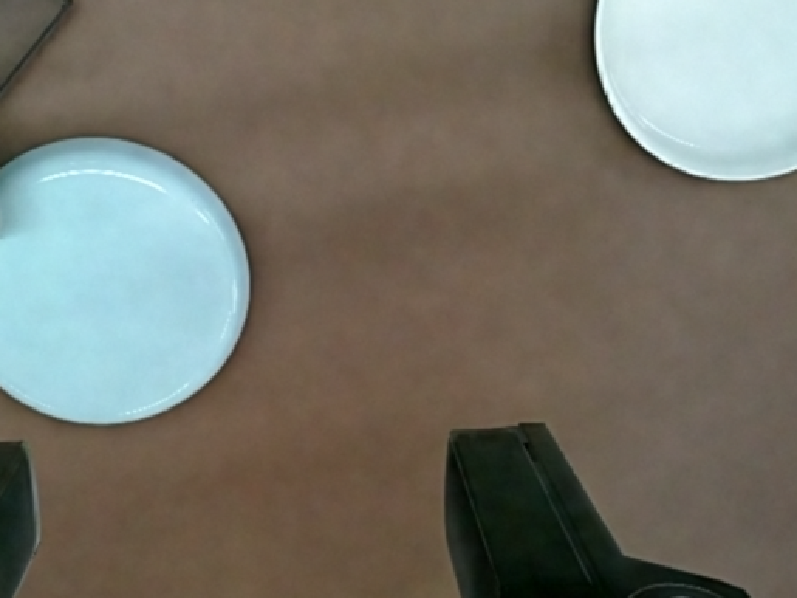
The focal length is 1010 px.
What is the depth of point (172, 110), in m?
0.594
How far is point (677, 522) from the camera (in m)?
0.685
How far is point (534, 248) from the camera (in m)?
0.625
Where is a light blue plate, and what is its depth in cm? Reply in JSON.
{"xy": [51, 298], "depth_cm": 60.2}
